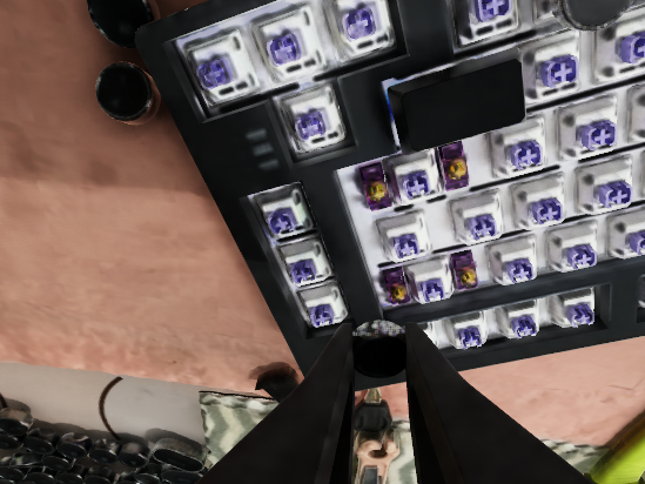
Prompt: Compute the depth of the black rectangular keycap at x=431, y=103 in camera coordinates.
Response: 10 cm

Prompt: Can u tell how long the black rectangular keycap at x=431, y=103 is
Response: 3 cm

